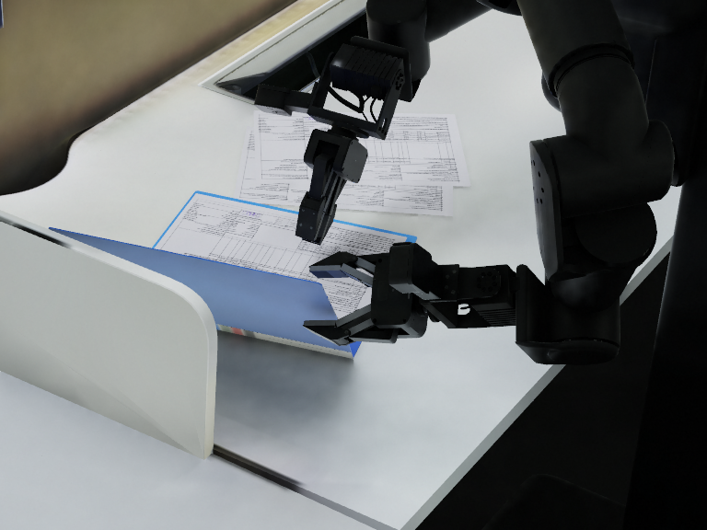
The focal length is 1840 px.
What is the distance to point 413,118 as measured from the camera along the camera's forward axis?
2.702 metres

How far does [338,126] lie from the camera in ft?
7.623

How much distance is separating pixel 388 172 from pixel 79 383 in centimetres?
65.7

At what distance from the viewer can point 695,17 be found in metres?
1.953

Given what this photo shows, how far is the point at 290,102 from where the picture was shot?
2.347m

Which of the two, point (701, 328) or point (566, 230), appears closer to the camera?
point (566, 230)

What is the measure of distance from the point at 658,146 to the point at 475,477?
1.570m

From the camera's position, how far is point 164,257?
6.567 ft

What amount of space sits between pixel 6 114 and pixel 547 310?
0.905 m

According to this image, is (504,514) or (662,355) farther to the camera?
(504,514)

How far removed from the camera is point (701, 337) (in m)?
2.167

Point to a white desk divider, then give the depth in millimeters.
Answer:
(135, 379), 2025 millimeters

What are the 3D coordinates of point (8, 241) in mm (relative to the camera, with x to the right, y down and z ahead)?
(-380, -26, 2030)

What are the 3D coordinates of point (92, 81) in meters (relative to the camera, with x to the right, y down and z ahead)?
(-0.373, -0.262, 2.629)

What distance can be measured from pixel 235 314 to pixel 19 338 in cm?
25.0

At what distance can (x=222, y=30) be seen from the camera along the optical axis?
2.889m

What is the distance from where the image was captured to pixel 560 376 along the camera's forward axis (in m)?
3.440

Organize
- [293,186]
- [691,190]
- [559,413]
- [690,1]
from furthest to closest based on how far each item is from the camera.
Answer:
[559,413] → [293,186] → [691,190] → [690,1]
